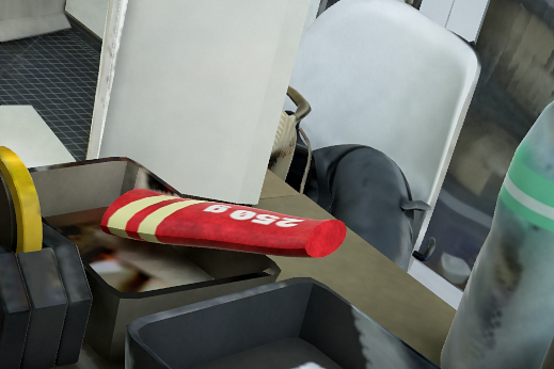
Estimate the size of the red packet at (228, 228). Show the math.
Actual size: about 15.4 cm
Edges: (107, 209), (339, 246)
Size in pixels = sqrt((339 - 107)^2 + (246 - 209)^2) = 235 px
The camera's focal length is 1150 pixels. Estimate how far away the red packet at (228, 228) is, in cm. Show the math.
Distance = focal length * actual size / size in pixels = 1150 * 15.4 / 235 = 75.4 cm
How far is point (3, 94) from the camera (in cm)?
94.0
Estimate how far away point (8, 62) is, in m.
1.002
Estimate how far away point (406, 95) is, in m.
1.529
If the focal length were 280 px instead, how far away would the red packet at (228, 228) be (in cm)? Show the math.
Distance = focal length * actual size / size in pixels = 280 * 15.4 / 235 = 18.3 cm
